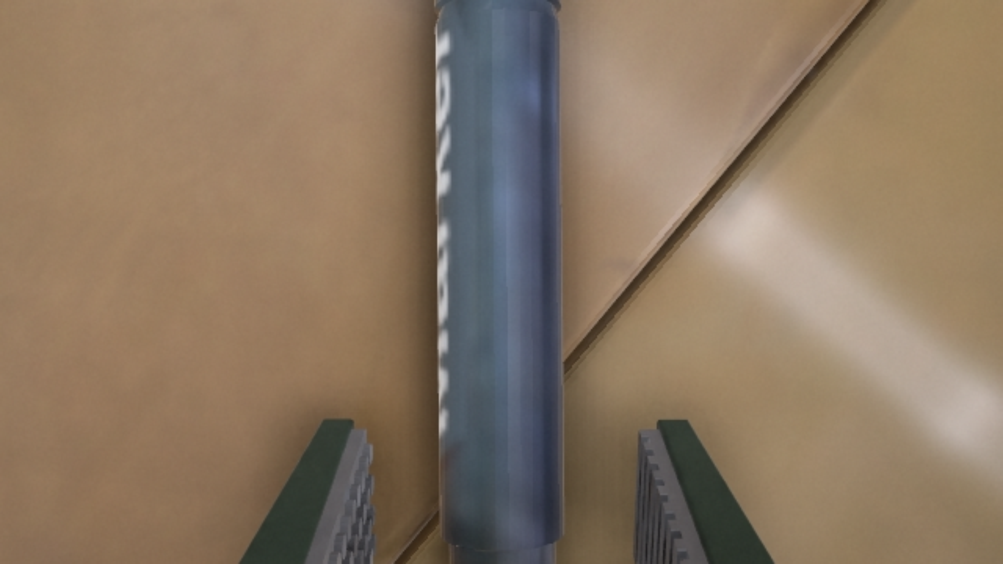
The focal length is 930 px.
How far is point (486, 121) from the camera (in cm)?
13.7
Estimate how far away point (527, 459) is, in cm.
13.7
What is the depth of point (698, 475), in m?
0.123
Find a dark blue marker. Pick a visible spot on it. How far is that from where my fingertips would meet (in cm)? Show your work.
Where the fingertips would meet: pixel (505, 493), depth ~ 14.2 cm
Dark blue marker: pixel (497, 248), depth ~ 13.6 cm
Forward = object depth - fingertip depth = 13.6 - 14.2 = -0.6 cm
Right of the fingertips ~ -0.1 cm
Down from the fingertips ~ -3.7 cm
Distance = sqrt(forward**2 + right**2 + down**2) = sqrt((-0.6)**2 + (-0.1)**2 + (-3.7)**2) = 3.7 cm
